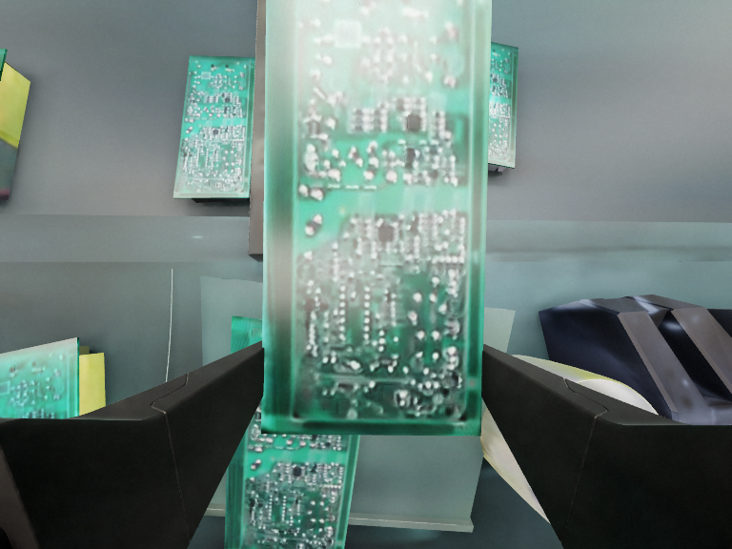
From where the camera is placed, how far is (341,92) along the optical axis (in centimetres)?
9.0

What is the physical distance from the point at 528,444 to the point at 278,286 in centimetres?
9.3

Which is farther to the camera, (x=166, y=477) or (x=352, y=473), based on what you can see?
(x=352, y=473)

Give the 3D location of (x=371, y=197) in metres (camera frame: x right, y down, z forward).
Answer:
(0.002, -0.029, 0.091)

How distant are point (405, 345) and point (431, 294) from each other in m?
0.022

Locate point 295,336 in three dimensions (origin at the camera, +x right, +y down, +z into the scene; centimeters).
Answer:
(-2.6, 2.3, 9.1)

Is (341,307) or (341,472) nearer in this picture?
(341,307)

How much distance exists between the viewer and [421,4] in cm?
9.1

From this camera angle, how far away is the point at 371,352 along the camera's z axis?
0.091 m

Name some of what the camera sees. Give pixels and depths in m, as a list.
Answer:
- green circuit board (347, 353): 0.091 m

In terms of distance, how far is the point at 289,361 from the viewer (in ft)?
0.297

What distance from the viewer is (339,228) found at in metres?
0.091

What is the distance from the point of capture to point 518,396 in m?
0.074

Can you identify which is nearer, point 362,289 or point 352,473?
point 362,289

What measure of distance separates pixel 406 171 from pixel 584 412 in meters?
0.086

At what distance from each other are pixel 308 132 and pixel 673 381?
0.897 feet

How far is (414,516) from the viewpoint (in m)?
0.199

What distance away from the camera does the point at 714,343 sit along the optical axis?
178 mm
